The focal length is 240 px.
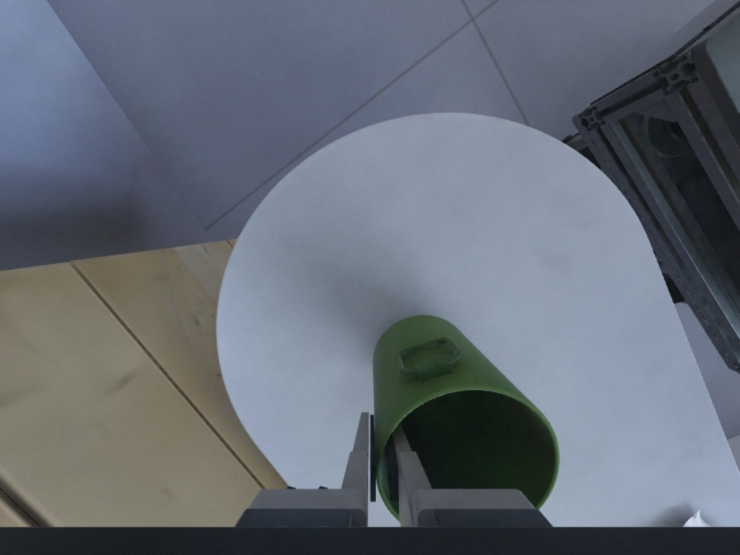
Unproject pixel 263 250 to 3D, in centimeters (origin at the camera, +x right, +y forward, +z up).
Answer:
(-9.0, 20.3, 2.3)

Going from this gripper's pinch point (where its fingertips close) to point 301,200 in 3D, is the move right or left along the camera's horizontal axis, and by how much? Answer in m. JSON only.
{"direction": "left", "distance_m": 0.060}

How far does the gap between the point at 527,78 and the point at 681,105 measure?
1.338ft

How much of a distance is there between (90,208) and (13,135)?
116 mm

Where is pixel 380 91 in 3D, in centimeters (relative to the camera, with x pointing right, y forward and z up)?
(2.3, 54.7, 42.2)

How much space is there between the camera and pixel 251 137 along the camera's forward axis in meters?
0.57

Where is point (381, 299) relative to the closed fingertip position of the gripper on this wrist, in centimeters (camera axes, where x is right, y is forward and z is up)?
(0.5, 7.7, 6.2)

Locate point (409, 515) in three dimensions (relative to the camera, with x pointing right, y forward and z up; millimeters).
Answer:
(10, 63, -61)

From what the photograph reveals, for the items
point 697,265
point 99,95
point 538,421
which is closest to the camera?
point 538,421

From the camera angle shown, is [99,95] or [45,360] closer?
[45,360]

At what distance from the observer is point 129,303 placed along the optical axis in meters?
0.24

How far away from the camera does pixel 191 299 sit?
0.963 feet

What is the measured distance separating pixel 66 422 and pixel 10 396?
3.3 cm

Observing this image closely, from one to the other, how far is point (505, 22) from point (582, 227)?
2.008 feet

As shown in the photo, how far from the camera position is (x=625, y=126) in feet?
1.01

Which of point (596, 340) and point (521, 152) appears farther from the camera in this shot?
point (596, 340)

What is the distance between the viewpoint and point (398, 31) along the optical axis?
0.53 m

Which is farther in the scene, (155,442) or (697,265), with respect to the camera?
(697,265)

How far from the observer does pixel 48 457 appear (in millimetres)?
153

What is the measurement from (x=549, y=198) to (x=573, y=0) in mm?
673

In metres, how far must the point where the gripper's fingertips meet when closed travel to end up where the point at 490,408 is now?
0.07

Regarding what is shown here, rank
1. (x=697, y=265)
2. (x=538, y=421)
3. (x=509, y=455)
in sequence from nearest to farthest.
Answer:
(x=538, y=421) < (x=509, y=455) < (x=697, y=265)

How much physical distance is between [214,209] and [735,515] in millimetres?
937

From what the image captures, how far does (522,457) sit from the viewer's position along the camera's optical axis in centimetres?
11.9

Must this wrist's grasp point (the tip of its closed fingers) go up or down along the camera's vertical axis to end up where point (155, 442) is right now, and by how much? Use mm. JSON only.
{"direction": "down", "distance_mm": 55}

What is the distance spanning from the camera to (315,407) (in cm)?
23.1

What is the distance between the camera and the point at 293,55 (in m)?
0.54
